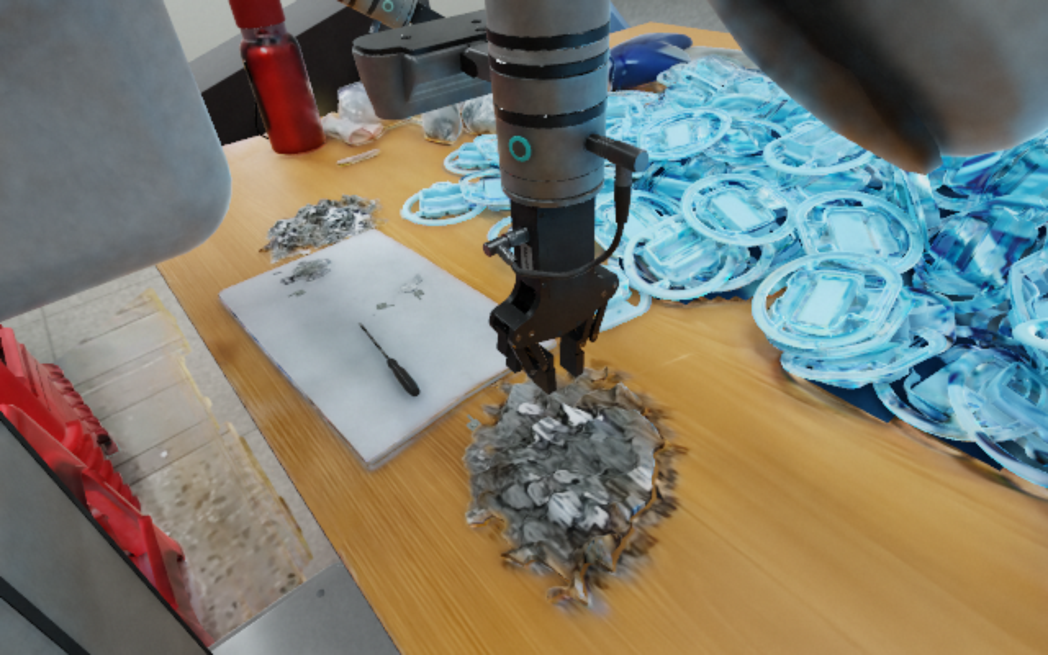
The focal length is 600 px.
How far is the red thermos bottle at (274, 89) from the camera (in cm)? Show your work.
Actual size ≈ 8.3 cm
Endpoints: (253, 95), (309, 80)
Size in the image = sqrt((309 - 253)^2 + (95 - 80)^2) = 58 px
Depth = focal length * actual size / size in the image = 600 * 8.3 / 58 = 85.9 cm
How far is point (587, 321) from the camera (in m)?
0.399
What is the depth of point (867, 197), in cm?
55.1
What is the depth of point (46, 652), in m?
0.316
